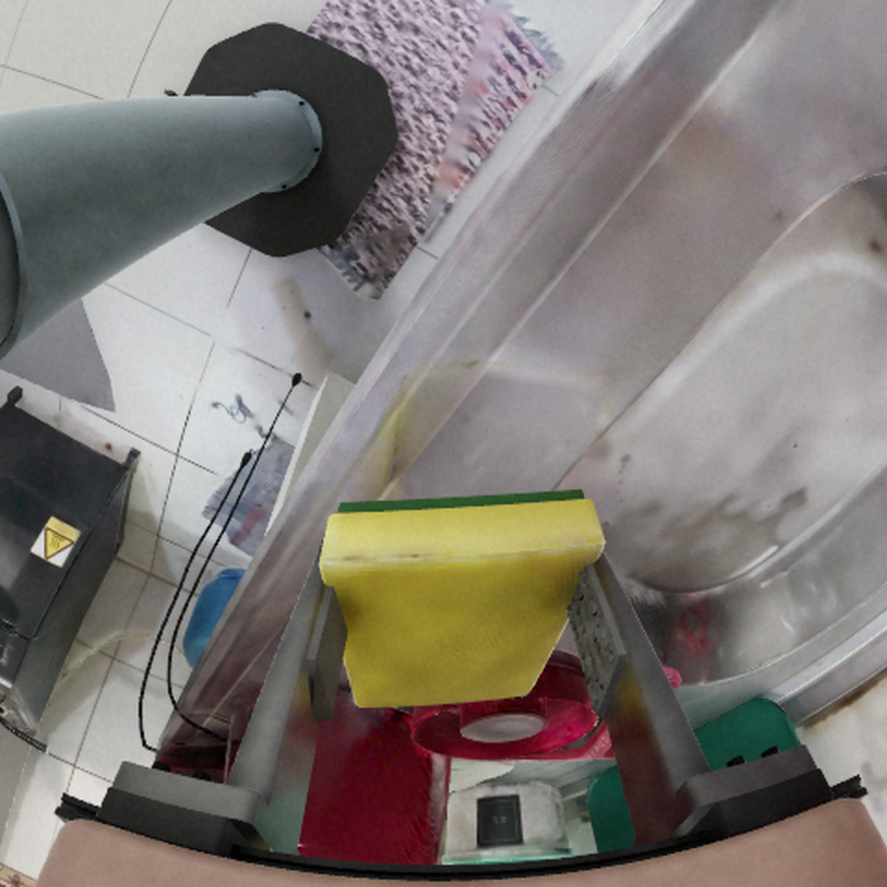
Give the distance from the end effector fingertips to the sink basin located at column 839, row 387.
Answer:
32.4 cm
